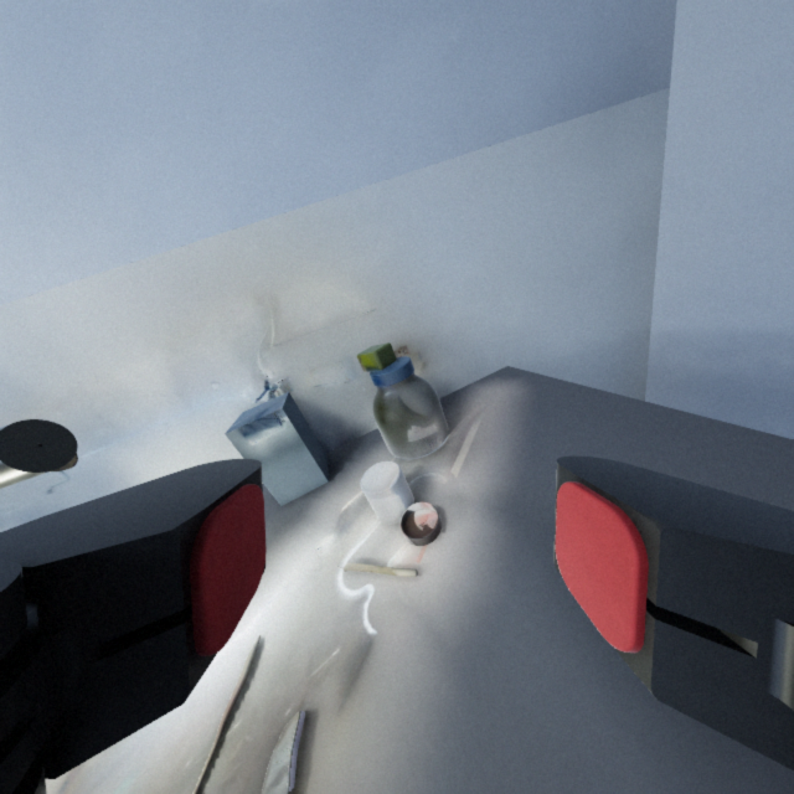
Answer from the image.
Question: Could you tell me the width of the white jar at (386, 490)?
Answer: 6.8 cm

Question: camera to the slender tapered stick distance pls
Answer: 26.5 cm

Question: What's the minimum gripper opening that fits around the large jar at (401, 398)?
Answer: 13.7 cm

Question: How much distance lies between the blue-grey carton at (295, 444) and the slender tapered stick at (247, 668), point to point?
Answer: 29.9 cm

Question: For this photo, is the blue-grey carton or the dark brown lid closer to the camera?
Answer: the dark brown lid

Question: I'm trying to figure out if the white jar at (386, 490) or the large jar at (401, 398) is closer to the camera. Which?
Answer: the white jar

